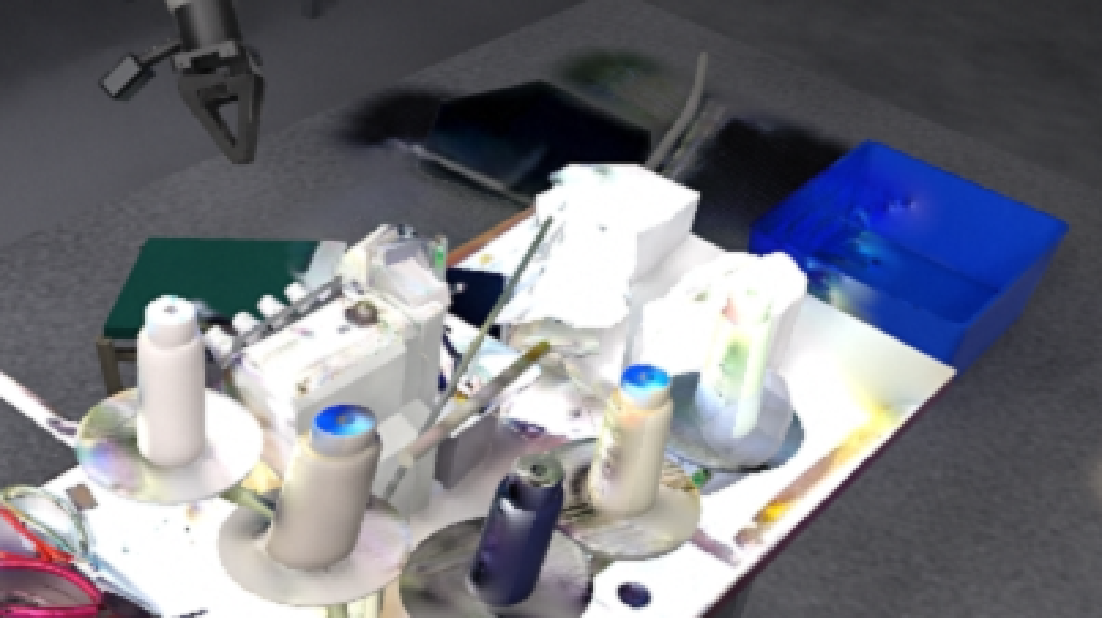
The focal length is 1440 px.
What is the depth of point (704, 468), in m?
1.194
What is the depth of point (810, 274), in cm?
299.9
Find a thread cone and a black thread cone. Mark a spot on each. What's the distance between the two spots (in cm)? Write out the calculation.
Thread cone: pixel (181, 378), depth ≈ 96.7 cm
Black thread cone: pixel (499, 581), depth ≈ 99.2 cm
Offset in the image plane ≈ 25.5 cm
Depth offset = 99.2 - 96.7 = 2.5 cm
Distance = √(offset in the image plane² + depth offset²) = √(25.5² + 2.5²) = 25.6 cm
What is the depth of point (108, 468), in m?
1.008
